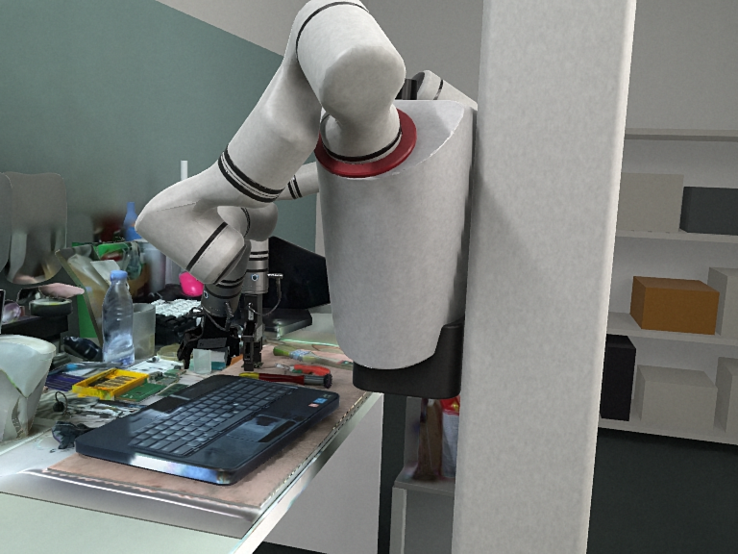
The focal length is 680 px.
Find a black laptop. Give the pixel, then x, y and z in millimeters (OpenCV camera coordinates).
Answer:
(178, 439), at (-260, 221, 928)

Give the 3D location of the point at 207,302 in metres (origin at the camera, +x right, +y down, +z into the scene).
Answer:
(-0.246, 0.039, 1.031)

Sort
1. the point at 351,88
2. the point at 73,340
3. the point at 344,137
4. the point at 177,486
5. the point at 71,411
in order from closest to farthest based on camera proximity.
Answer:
the point at 351,88 < the point at 344,137 < the point at 177,486 < the point at 71,411 < the point at 73,340

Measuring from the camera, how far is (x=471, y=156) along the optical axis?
2.459 ft

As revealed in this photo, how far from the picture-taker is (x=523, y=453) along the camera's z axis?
77.4 cm

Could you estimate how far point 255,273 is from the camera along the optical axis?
1300 mm

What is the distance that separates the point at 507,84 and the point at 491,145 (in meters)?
0.07

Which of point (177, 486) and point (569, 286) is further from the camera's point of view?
point (177, 486)

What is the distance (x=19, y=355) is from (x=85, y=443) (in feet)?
0.50

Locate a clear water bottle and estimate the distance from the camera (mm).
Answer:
[112,314], 1300 mm

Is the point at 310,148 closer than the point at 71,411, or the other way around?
the point at 310,148

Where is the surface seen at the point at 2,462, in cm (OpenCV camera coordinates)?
(-48.3, 24.4, 89.5)

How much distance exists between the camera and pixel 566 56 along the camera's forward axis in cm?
70.4

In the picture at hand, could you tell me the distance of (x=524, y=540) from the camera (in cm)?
78.7

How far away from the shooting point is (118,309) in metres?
1.30

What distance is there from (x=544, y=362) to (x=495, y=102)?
0.946 feet

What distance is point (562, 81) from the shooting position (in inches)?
27.90

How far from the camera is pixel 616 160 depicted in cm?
70.8

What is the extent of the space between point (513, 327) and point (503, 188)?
15.5cm
